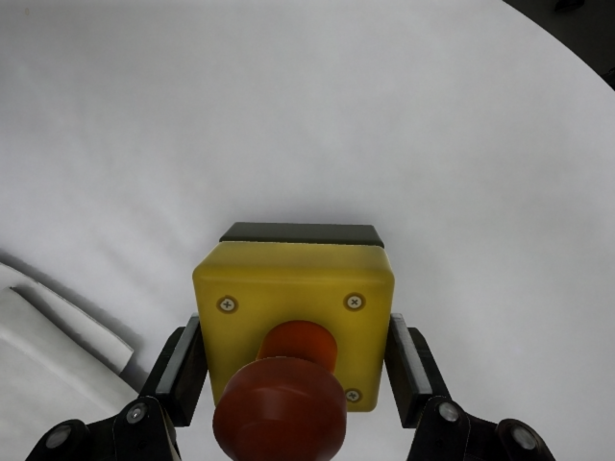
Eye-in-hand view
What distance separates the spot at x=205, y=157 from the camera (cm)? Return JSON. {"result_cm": 16.6}
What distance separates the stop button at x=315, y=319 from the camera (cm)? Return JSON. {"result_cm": 10.5}
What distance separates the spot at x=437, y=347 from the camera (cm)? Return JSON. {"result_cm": 20.7}
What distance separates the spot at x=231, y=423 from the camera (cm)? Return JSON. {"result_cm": 7.3}
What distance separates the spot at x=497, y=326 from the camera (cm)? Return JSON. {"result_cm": 20.0}
